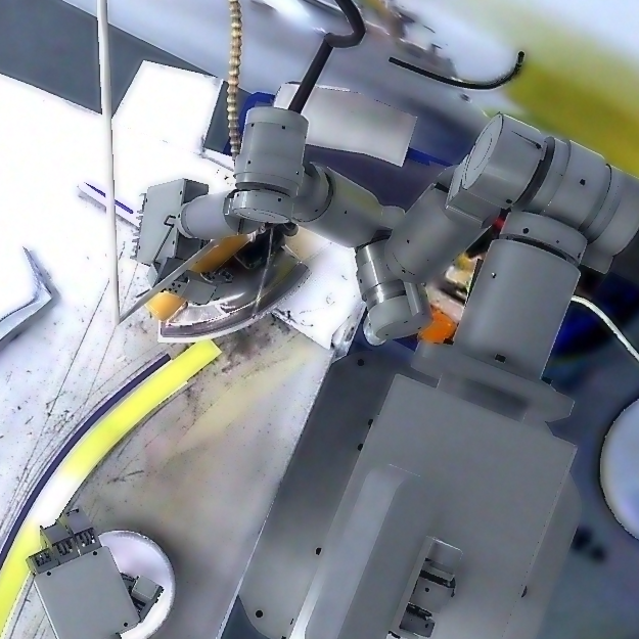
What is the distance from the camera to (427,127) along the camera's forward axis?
78.85 inches

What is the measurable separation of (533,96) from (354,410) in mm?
603

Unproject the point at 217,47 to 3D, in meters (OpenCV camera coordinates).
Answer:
(-0.204, -0.543, 2.192)

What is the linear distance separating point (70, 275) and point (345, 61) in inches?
25.53

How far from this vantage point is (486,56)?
1572 millimetres

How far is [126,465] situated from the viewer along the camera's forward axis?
1.508 m

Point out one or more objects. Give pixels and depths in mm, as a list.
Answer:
- ribbed iron cable [233,110]: 1377 mm
- silver iron [267,281]: 1435 mm
- white rectangular panel [346,121]: 1807 mm
- yellow curved strip [181,374]: 1518 mm
- black iron hose [294,106]: 1419 mm
- curved navy-edged white strip [52,471]: 1510 mm

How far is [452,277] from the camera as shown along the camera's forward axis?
177.5 centimetres

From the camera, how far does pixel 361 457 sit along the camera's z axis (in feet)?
3.366

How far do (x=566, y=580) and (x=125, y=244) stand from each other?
1.198m

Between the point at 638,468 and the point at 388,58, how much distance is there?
993 millimetres

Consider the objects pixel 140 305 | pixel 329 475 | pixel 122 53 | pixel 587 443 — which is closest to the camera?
pixel 140 305

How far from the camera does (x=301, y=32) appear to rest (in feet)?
6.111

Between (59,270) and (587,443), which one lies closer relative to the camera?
(59,270)

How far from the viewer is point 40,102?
1.592 meters

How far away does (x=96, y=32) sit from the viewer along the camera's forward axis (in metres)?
2.430

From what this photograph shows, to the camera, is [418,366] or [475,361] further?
[418,366]

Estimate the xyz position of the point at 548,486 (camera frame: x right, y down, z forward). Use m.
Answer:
(0.203, 0.147, 0.972)
